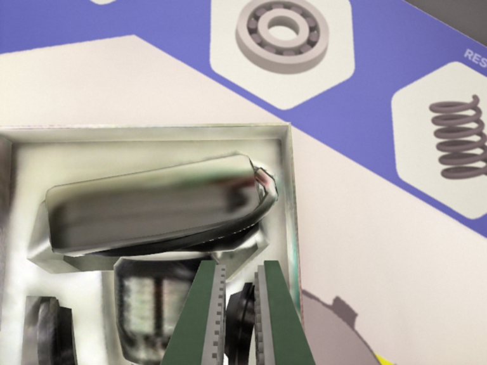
What's the hand-relative offset to the dark rounded block located at [92, 218]? Tell me briefly.
Should be 48 mm left, 23 mm up and 10 mm forward.
Ignoring left-right and up-down, how far ahead of the fingers along the approach axis is point [434, 172]? Tell me briefly.
About 76 mm along the axis.
How far should the hand move laterally to line up with point [408, 81]? Tell me briefly.
84 mm right or so.
Please report the up or down distance, in the wrist camera image, between the gripper's pointing line and point [408, 81]. Tell me briefly.
Point [408, 81] is 67 mm up.
Is point [434, 127] right of the gripper or left of it? Tell me briefly.
The answer is right.
Say the move that gets the fingers lined up with point [434, 172]. Reply in plain English.
93 mm right and 25 mm up to line up with point [434, 172].
